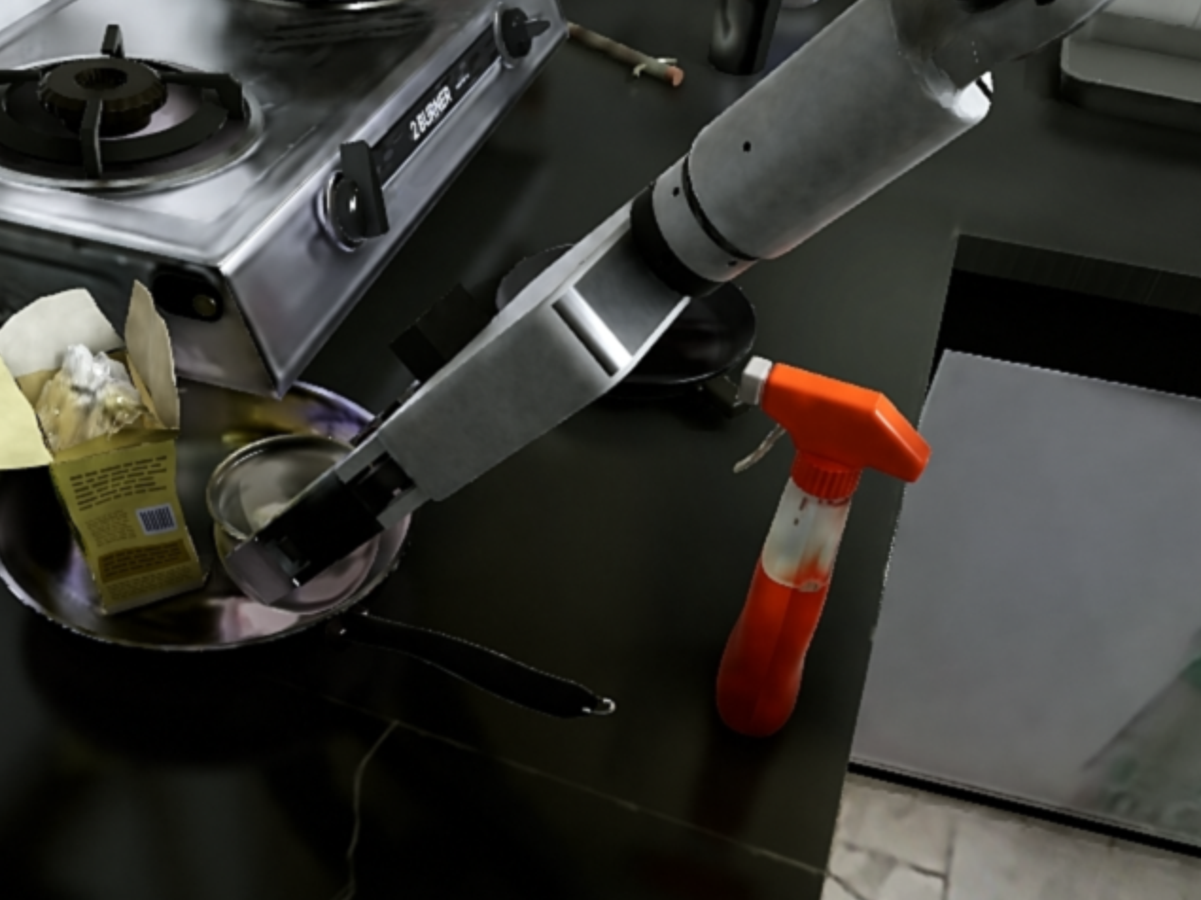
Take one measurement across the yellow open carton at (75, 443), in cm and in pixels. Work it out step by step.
Physical size ≈ 16.3 cm
Edges: (54, 295), (97, 587)
Apparent size = √((97 - 54)² + (587 - 295)²) = 295 px
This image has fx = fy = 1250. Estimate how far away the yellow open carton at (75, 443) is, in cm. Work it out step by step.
Distance = focal length × physical size / apparent size = 1250 × 16.3 / 295 = 69.1 cm
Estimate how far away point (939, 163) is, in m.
1.23
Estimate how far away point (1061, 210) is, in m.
1.18
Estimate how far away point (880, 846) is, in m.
1.64
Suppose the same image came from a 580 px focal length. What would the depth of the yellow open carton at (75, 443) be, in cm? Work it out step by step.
Distance = focal length × physical size / apparent size = 580 × 16.3 / 295 = 32.0 cm
